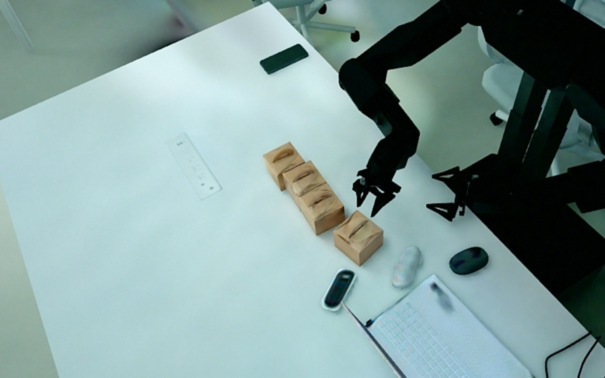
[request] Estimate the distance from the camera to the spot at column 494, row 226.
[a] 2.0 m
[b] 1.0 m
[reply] [a] 2.0 m
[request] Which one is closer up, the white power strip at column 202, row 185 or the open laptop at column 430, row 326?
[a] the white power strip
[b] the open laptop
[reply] [b] the open laptop
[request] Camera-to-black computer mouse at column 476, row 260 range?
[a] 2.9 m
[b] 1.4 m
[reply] [b] 1.4 m
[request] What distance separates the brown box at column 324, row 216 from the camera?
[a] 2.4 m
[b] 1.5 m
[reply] [b] 1.5 m
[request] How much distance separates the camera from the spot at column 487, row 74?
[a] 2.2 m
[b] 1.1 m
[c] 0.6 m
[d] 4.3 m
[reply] [a] 2.2 m
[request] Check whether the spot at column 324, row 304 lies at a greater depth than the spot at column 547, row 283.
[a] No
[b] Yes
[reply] [a] No
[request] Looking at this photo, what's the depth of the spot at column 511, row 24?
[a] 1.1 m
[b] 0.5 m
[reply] [a] 1.1 m
